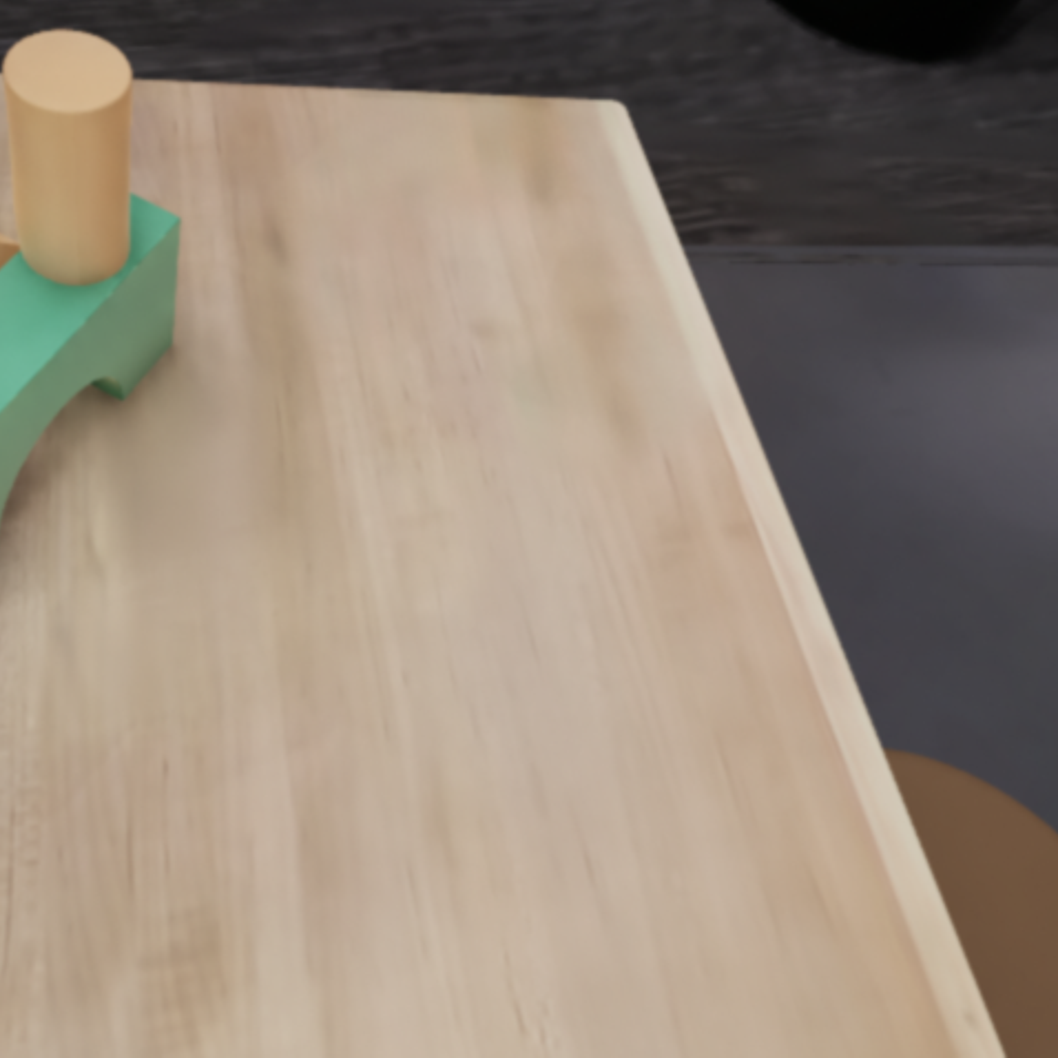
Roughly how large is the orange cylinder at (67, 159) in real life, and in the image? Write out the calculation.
Actual size ≈ 8.5 cm
Edge pixels: (67, 30), (67, 285)
Apparent size = 285 − 30 = 255 px
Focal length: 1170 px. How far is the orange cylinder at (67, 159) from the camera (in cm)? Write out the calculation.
Depth = focal length × actual size ÷ apparent size = 1170 × 8.5 ÷ 255 = 39.0 cm
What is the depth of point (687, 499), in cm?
49.8
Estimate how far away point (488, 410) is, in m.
0.51
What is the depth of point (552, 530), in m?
0.47
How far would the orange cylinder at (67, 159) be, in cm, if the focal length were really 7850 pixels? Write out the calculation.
Depth = focal length × actual size ÷ apparent size = 7850 × 8.5 ÷ 255 = 261.7 cm
